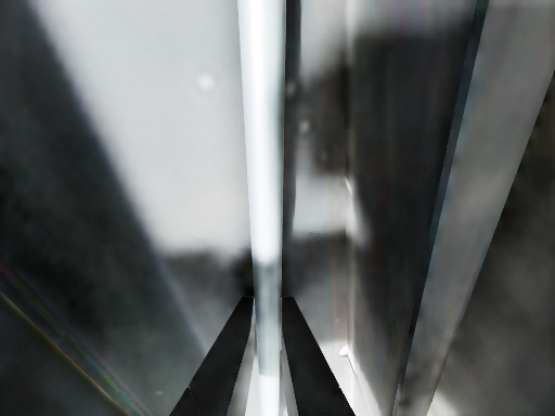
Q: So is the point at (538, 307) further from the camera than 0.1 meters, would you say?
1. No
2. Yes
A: 1
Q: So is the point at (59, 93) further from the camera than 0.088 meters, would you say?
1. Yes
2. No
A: 2
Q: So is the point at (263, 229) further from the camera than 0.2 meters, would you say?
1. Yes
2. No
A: 2
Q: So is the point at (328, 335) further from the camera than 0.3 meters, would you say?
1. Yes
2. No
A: 2
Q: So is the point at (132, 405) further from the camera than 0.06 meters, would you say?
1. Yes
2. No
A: 1
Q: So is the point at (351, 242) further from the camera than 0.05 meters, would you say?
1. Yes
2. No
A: 1
